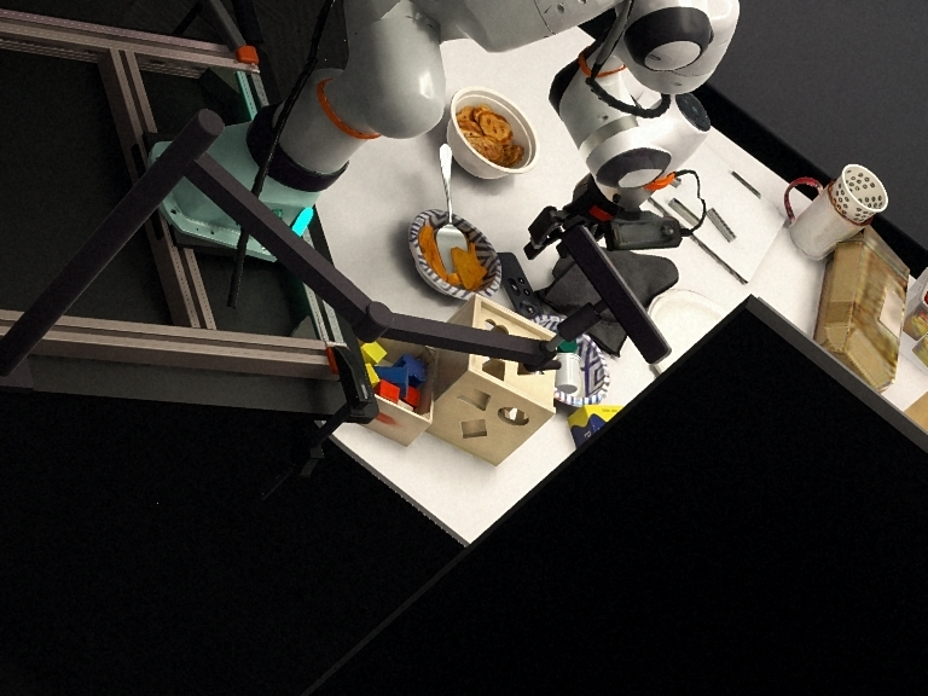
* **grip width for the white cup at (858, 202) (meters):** 0.08
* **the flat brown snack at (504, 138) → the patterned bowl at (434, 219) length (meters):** 0.25
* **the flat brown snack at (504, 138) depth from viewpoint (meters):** 4.71
